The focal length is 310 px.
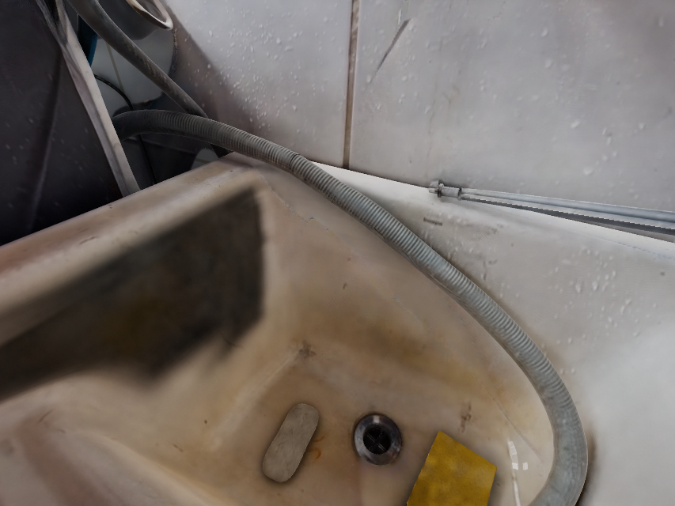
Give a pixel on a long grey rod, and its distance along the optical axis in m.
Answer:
(615, 217), 0.231 m

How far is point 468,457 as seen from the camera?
14.40 inches

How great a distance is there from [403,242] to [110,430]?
30.0 cm

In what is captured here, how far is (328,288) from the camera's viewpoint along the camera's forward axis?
1.413ft

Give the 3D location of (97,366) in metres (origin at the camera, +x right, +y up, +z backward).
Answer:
(-0.196, -0.093, -0.263)

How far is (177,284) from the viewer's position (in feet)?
1.013

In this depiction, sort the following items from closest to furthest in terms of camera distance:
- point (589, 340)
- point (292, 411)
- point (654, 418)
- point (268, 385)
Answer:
point (654, 418)
point (589, 340)
point (292, 411)
point (268, 385)

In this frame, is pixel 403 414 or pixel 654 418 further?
pixel 403 414

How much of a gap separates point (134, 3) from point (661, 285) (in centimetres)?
54.8

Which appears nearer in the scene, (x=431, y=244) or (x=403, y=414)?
(x=431, y=244)

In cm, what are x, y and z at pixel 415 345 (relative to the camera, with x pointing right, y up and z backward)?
(10.4, -12.3, -40.9)

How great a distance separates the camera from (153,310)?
0.965 ft

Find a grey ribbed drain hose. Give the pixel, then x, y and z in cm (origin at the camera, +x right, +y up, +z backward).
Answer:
(542, 371), at (18.7, -10.8, -27.4)

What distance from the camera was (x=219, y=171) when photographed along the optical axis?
0.343 meters

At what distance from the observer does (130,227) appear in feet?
0.848

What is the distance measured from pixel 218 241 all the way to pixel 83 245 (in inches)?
4.73

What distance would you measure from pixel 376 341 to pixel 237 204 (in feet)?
0.850

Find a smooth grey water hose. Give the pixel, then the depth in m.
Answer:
(140, 61), 0.296 m

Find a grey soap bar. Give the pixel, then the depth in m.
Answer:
(289, 445), 0.379 m

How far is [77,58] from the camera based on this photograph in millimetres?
274

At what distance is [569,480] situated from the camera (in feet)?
0.896
